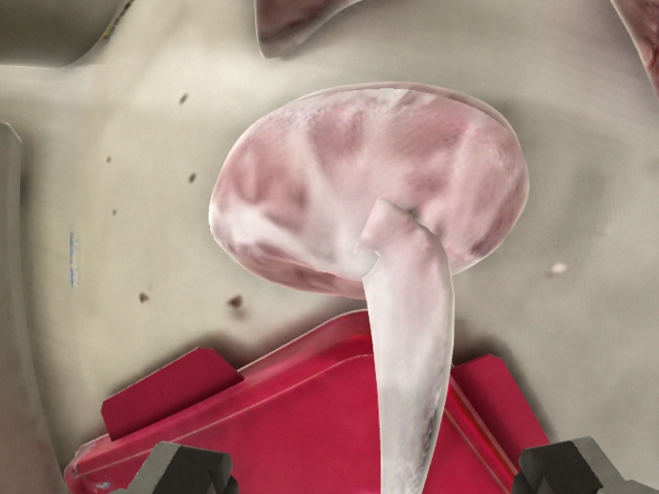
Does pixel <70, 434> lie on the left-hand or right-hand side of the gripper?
left

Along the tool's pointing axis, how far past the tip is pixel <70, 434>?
111 millimetres

